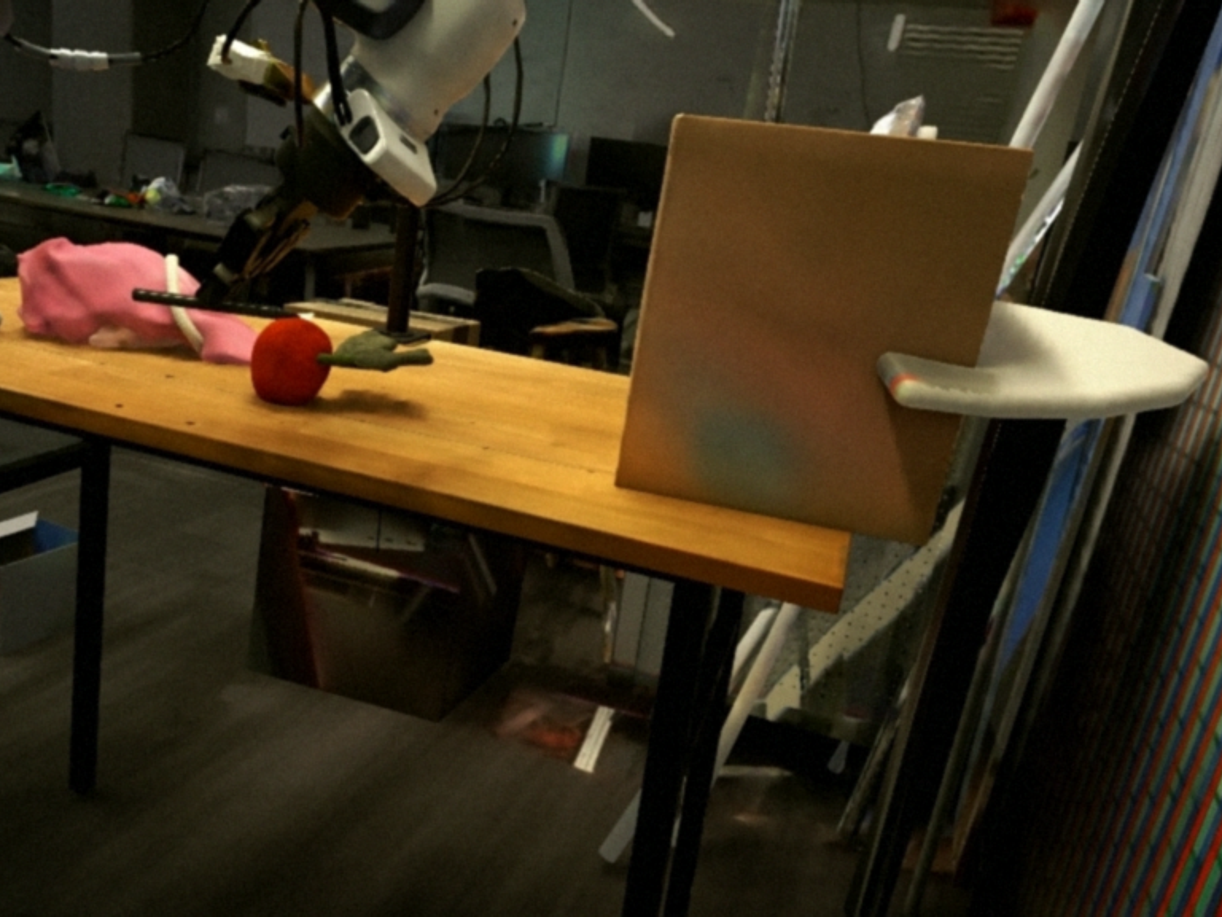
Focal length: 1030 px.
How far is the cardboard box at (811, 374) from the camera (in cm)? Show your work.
True span ~ 31.0 cm
Edges: (786, 520), (854, 131)
Span in pixels = sqrt((854 - 786)**2 + (520 - 131)**2) = 395 px
Distance = focal length * true span / span in pixels = 1030 * 31.0 / 395 = 80.8 cm
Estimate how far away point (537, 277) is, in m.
2.314
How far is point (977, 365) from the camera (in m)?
0.802
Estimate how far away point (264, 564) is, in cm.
219.6
